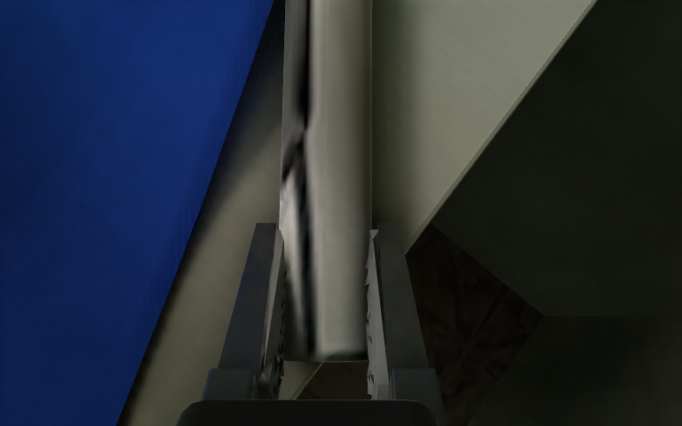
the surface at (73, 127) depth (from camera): 13.3 centimeters
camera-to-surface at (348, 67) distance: 12.6 centimeters
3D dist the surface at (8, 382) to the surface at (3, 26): 8.0 centimeters
